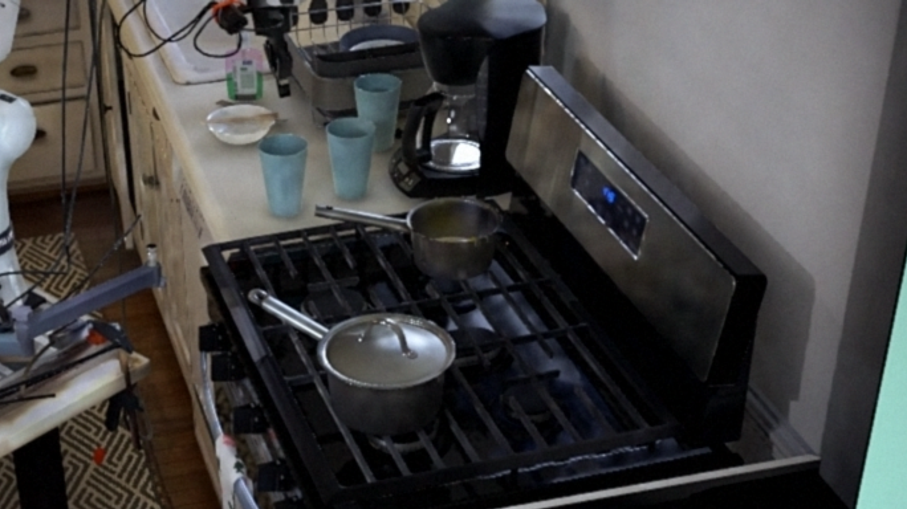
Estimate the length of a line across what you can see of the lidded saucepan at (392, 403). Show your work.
True size: about 15.6 cm
Endpoints: (331, 404), (441, 403)
Apparent size = sqrt((441 - 331)^2 + (404 - 403)^2) = 110 px
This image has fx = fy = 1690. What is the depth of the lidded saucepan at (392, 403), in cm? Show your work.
Distance from the camera = focal length * true size / apparent size = 1690 * 15.6 / 110 = 239.7 cm
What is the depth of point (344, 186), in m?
3.048
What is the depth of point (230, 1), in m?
3.106
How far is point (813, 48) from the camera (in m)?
2.162
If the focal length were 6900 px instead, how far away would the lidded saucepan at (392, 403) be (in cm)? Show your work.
Distance from the camera = focal length * true size / apparent size = 6900 * 15.6 / 110 = 978.5 cm
